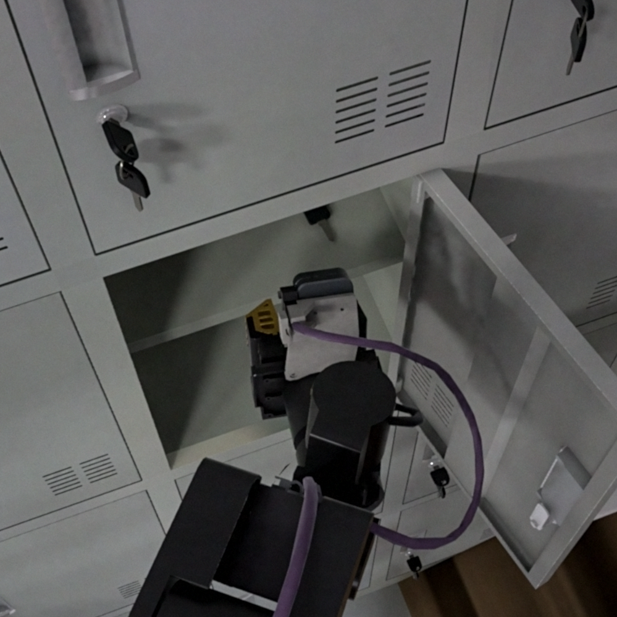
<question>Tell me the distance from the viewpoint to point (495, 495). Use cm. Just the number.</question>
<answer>114.5</answer>
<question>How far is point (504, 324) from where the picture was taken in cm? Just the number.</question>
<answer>86.8</answer>
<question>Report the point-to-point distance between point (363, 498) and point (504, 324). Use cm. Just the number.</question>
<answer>17.3</answer>
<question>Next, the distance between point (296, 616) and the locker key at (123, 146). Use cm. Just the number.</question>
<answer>28.7</answer>
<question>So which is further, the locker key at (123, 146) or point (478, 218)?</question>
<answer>point (478, 218)</answer>
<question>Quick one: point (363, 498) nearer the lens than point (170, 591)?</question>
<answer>no</answer>
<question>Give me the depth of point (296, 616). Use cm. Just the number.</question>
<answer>52.4</answer>
